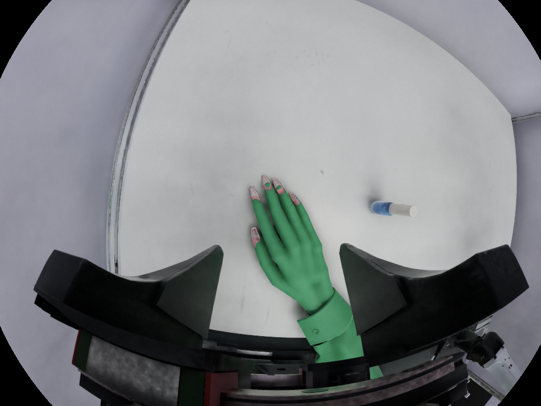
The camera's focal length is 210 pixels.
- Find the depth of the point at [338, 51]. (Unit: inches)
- 11.3 inches
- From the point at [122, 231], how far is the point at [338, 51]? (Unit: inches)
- 18.7 inches
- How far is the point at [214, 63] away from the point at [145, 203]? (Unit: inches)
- 9.5 inches
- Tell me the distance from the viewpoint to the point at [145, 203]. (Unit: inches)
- 10.6 inches
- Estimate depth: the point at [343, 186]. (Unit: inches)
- 11.6 inches
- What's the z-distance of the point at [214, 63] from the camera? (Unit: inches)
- 10.7 inches
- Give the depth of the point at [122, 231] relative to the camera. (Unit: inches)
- 10.5 inches
